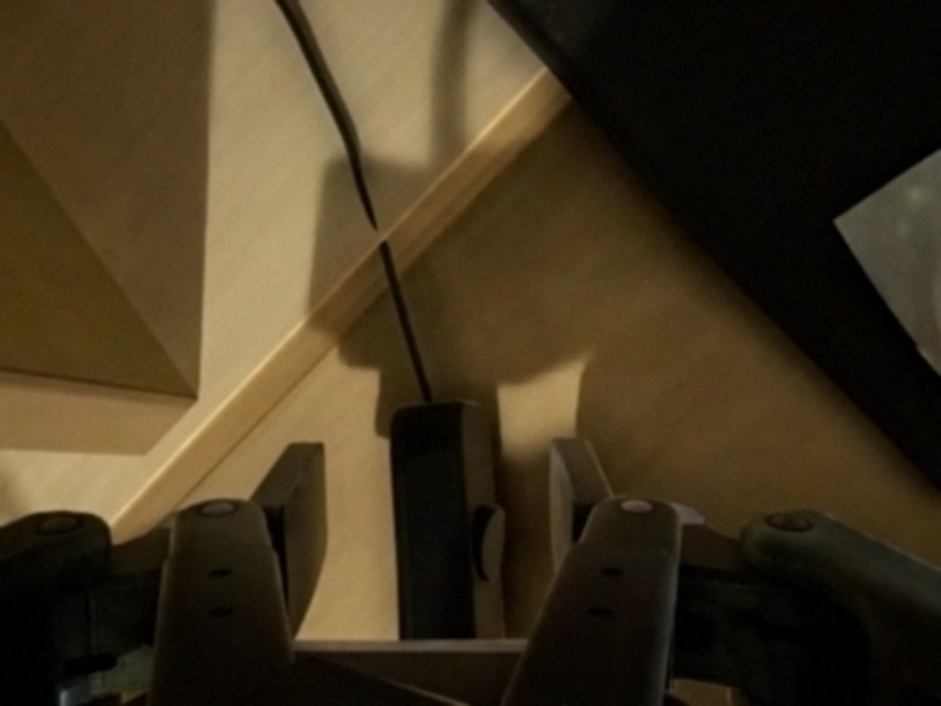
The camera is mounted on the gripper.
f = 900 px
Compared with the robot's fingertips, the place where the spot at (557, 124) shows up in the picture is higher.
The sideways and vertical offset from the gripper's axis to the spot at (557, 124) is 2.5 cm to the right and 6.9 cm up.
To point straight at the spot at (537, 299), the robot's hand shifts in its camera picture up.
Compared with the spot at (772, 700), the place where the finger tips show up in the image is higher.
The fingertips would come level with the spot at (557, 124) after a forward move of 4.0 cm.
